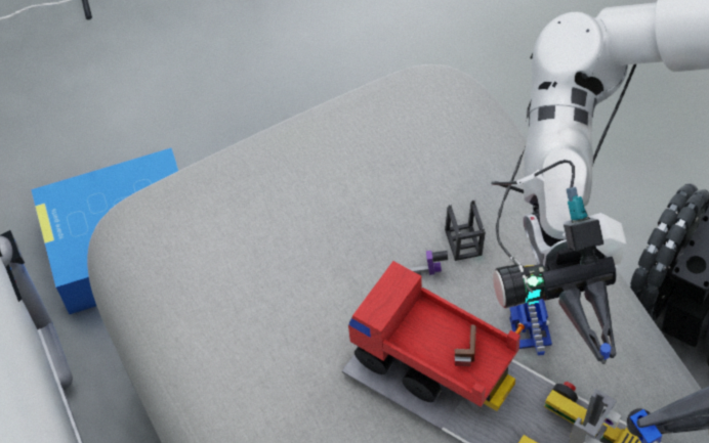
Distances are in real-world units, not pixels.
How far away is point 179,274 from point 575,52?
0.580 m

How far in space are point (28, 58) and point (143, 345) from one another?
0.813 meters

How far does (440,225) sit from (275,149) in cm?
24.3

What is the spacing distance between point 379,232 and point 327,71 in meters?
0.648

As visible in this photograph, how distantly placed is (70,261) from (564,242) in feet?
3.042

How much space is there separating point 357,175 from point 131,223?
11.20 inches

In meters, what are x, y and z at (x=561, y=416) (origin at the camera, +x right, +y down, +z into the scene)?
(0.231, 0.218, 1.746)

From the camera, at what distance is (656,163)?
2.371m

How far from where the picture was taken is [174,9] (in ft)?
8.465

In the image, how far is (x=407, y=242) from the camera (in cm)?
189.6

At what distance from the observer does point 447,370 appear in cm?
170.3

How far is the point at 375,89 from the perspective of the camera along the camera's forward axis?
205.3cm

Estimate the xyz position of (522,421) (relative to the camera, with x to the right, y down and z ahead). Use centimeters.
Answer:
(18.7, 22.3, 175.5)

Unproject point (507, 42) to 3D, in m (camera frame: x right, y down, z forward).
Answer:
(0.245, -0.287, 2.504)

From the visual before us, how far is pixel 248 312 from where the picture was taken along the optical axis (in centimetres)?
186.8

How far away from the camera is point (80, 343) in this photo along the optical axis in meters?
2.284

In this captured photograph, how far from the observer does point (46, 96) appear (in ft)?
8.229

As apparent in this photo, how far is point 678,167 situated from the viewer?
2364mm
